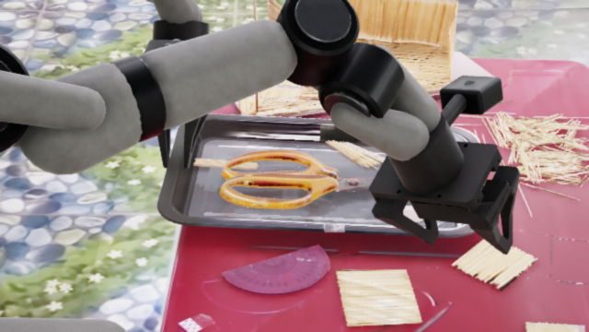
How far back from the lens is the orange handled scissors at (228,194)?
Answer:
The distance from the camera to the orange handled scissors at (228,194) comes out to 1.40 m.
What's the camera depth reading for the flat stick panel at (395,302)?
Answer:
The z-distance from the camera to the flat stick panel at (395,302) is 1.28 m.
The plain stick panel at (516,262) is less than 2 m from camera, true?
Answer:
yes
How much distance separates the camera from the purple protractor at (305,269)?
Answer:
The purple protractor at (305,269) lies at roughly 1.32 m from the camera.
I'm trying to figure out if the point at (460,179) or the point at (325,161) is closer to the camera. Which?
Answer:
Between the point at (460,179) and the point at (325,161), the lens is nearest to the point at (460,179).
